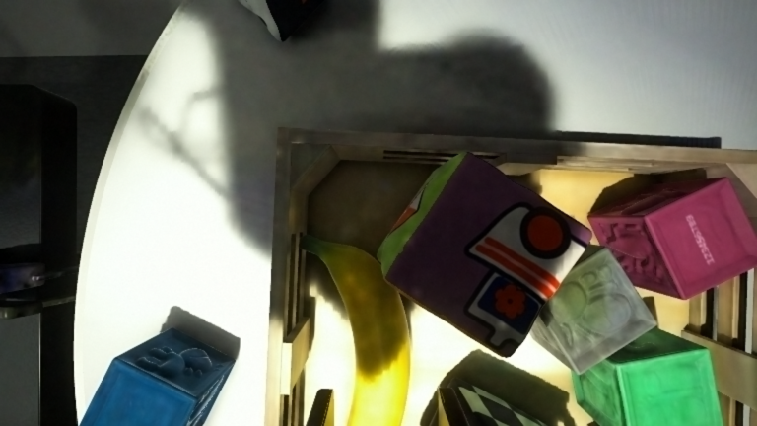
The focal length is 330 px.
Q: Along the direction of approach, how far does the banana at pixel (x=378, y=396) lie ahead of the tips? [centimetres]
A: Roughly 4.7 centimetres.
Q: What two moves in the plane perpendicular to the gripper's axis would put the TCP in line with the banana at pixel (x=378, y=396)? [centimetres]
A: 0.4 centimetres left, then 2.4 centimetres down.
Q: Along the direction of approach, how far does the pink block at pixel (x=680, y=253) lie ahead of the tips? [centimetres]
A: Roughly 3.6 centimetres.
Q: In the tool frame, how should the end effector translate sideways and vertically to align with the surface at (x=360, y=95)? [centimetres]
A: 1.7 centimetres left, then 17.5 centimetres up.
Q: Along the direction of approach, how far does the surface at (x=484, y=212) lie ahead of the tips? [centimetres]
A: Roughly 0.6 centimetres.
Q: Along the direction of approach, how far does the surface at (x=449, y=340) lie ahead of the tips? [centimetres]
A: Roughly 8.5 centimetres.
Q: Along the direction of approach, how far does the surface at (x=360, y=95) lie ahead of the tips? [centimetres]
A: Roughly 9.3 centimetres.
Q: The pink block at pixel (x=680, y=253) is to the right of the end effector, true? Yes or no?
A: Yes.
